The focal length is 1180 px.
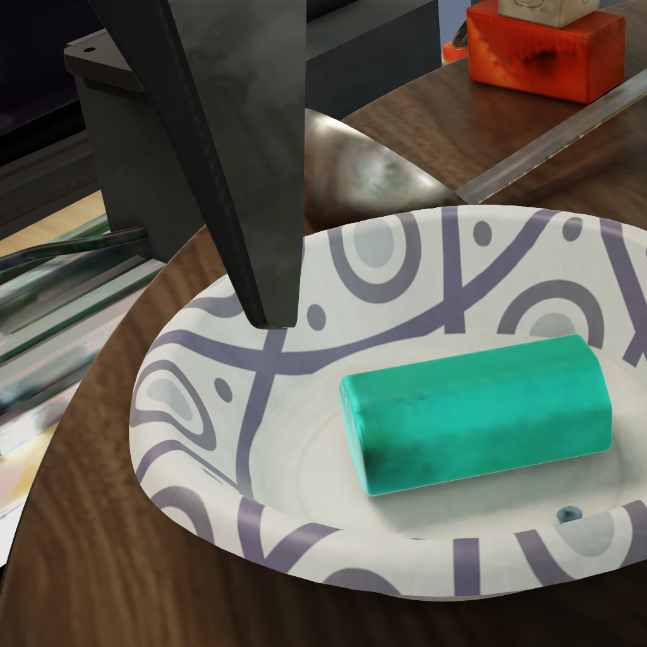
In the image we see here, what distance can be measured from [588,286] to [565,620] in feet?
0.334

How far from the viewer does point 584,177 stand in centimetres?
42.2

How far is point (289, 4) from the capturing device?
17.2 cm

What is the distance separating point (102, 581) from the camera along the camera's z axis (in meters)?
0.275

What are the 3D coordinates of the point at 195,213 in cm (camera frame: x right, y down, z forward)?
(-6.7, -5.8, 61.6)

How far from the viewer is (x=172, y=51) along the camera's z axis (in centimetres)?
14.0

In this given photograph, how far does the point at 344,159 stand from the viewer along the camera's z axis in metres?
0.344

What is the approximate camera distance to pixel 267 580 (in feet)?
0.883

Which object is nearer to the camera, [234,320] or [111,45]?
[234,320]

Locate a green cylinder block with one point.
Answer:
(501, 430)

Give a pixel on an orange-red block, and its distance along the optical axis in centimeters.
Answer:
(532,64), 48.2 centimeters

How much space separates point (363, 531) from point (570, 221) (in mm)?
105

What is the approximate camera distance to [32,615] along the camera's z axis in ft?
0.880

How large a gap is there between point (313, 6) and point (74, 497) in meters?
0.372

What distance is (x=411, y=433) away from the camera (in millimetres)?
269

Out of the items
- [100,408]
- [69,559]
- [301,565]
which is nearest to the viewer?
[301,565]

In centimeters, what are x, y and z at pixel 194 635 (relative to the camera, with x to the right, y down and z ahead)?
(-2.8, 6.8, 25.7)

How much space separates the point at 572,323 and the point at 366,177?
73 millimetres

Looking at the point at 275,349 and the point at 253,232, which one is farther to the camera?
the point at 275,349
